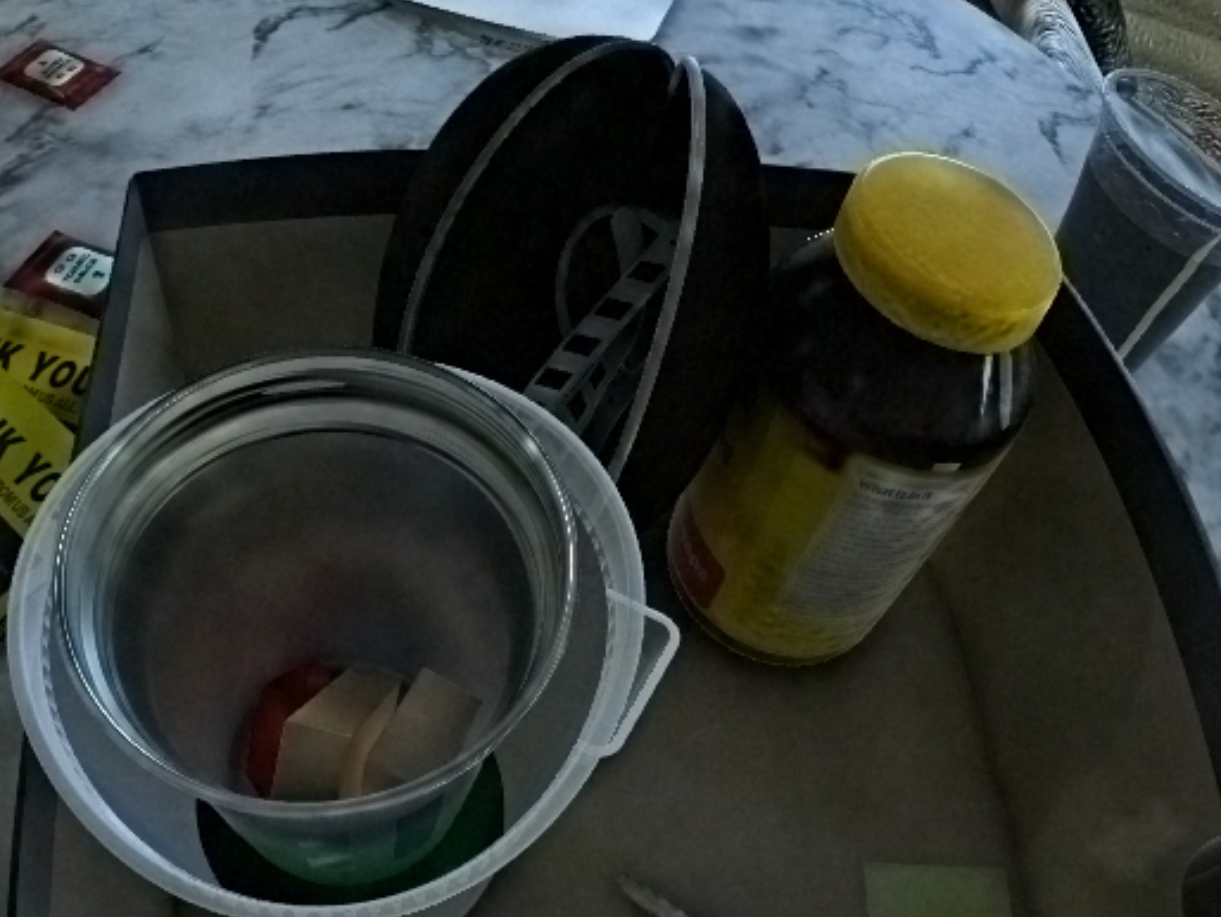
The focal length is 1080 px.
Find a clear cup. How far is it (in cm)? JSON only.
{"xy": [174, 661], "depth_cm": 24.2}
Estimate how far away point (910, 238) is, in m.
0.221
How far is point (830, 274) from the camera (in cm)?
24.4
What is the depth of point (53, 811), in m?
0.200
